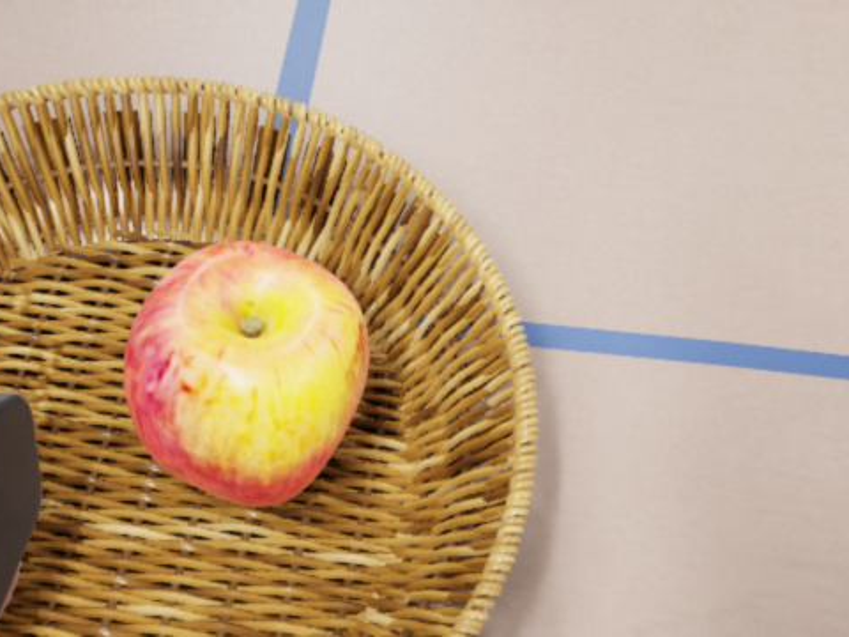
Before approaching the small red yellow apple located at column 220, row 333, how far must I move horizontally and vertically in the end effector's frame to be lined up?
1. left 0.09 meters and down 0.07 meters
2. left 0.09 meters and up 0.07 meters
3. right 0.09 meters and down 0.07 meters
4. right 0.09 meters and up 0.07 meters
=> 1
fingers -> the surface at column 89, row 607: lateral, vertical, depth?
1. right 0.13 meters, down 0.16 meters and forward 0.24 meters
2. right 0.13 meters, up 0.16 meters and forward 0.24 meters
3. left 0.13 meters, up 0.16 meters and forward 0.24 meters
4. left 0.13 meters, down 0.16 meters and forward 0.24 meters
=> 4
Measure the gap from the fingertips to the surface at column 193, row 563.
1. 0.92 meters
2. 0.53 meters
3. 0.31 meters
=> 3
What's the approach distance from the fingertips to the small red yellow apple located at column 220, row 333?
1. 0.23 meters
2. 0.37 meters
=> 1
